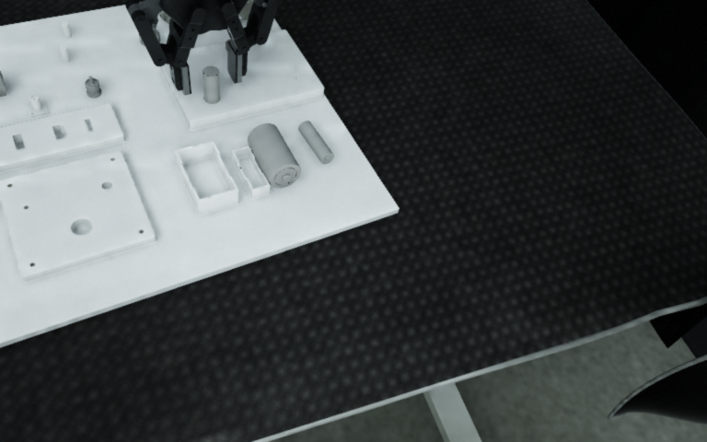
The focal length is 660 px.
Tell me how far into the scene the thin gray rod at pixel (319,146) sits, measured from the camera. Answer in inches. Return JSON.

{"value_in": 26.0}

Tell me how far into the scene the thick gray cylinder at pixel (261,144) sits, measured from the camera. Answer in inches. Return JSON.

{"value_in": 24.9}

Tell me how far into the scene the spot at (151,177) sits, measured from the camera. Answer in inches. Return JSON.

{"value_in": 24.7}

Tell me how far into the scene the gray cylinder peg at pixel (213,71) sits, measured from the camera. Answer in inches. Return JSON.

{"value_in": 25.7}

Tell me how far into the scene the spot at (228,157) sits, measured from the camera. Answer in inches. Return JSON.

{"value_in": 25.8}

